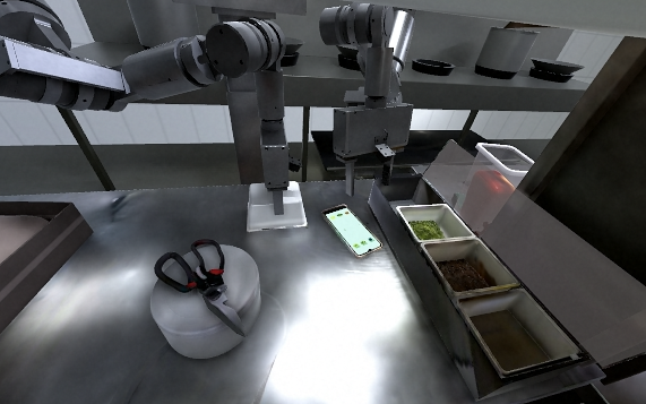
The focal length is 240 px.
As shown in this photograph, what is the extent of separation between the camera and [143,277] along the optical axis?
46.0 centimetres

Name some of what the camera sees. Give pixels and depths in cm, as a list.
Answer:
- round whitish container (173, 302): 34.3 cm
- white rectangular container (261, 207): 51.9 cm

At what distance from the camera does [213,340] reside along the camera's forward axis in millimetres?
337

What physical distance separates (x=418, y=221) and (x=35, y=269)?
2.397ft

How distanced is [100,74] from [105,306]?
37.9 centimetres

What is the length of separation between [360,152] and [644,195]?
0.40 m

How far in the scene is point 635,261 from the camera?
33.6 cm

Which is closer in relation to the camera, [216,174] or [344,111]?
[344,111]

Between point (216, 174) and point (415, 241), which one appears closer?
point (415, 241)

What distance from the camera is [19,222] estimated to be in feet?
1.48

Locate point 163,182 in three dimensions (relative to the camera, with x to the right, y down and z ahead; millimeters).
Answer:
(-1319, -162, 2044)

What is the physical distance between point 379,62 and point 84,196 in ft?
2.48

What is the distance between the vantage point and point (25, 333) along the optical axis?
0.38 meters

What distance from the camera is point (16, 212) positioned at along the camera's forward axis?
485mm

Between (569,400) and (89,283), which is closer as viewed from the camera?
(89,283)

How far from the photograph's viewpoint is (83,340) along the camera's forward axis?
0.38 meters

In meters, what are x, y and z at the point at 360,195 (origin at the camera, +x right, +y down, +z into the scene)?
(0.113, -0.020, 0.712)

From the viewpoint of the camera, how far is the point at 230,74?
0.997 ft
